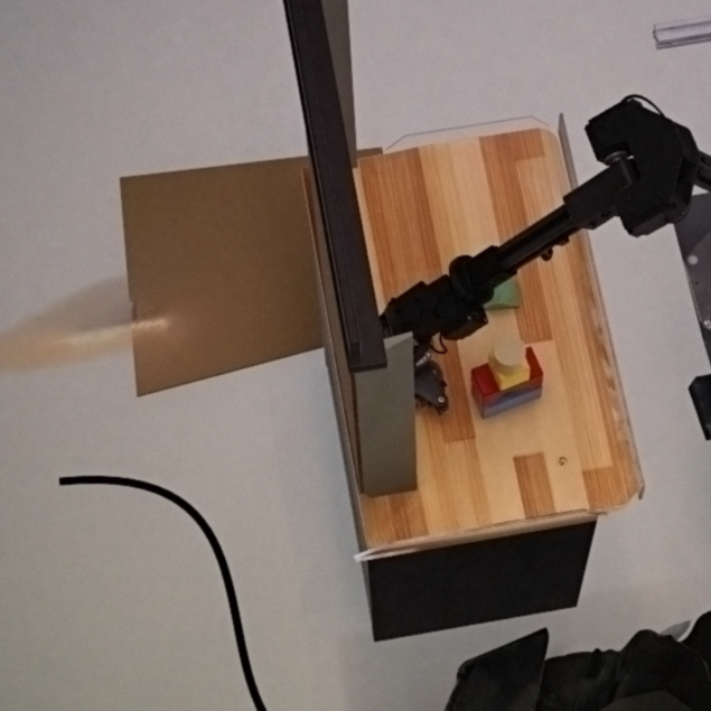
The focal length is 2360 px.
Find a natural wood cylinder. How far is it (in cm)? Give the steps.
Position in the image: (504, 356)
Edge pixels: (509, 334), (509, 376)
Size in the image = 376 - 334 = 42 px
True size ≈ 3.8 cm
Distance from the camera = focal length * true size / size in the image = 2360 * 3.8 / 42 = 213.5 cm
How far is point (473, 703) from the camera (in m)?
2.07
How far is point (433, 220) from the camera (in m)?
2.27
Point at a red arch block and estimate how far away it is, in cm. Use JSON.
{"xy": [485, 376], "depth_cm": 214.2}
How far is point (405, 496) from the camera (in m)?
2.16
